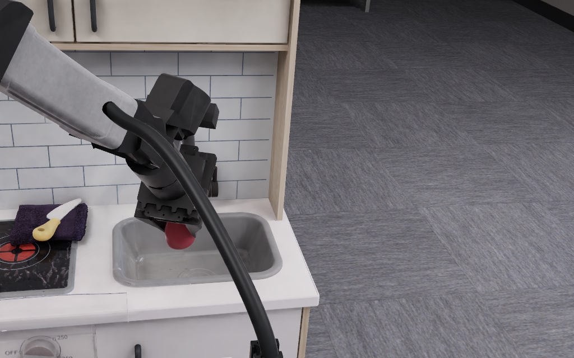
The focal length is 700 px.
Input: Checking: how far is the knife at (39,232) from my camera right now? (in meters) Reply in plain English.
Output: Its depth is about 1.00 metres.
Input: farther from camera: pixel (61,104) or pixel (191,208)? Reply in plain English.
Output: Pixel (191,208) sits farther back.
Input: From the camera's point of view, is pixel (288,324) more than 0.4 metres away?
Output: yep
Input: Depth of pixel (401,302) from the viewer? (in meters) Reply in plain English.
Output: About 2.02 metres from the camera.
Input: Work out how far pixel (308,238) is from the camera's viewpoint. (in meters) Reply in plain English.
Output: About 2.29 metres from the camera.
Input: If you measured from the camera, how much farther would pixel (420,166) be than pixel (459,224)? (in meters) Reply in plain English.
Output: Estimated 0.38 metres.
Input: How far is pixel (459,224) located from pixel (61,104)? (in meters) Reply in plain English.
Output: I get 2.00 metres.
